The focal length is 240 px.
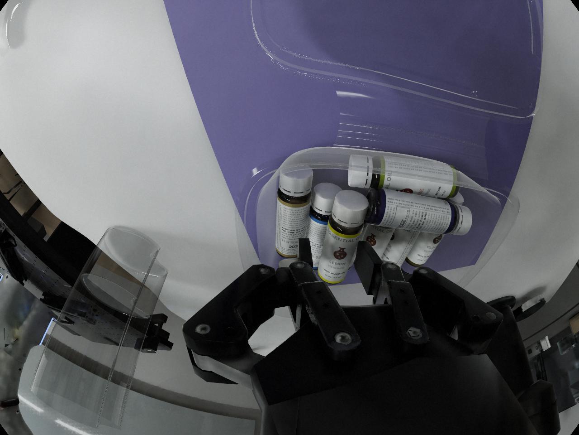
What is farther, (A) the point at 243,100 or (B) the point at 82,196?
(B) the point at 82,196

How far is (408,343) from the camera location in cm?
6.7

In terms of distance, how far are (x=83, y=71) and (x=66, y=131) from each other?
2.65 inches

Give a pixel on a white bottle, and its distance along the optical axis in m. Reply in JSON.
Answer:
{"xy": [339, 254], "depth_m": 0.163}

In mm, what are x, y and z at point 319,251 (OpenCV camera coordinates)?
(24, 27, 192)

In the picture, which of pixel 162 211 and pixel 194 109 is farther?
pixel 162 211

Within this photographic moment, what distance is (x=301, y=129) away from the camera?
6.01 inches

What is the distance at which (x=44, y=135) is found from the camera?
0.15m

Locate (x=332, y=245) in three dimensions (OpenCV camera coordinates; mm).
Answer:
(29, 19, 161)

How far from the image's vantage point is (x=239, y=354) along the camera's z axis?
0.245 ft

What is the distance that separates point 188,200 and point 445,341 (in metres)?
0.21

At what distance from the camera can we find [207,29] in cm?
10.8

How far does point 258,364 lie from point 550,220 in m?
0.37

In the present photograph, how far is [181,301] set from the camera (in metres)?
0.34

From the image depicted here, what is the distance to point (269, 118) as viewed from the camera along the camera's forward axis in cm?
14.8

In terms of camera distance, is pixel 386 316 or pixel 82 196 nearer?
pixel 386 316

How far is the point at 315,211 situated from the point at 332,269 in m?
0.04

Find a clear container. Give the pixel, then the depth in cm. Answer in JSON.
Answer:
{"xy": [110, 311], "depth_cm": 16.8}

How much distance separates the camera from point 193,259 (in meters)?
0.26
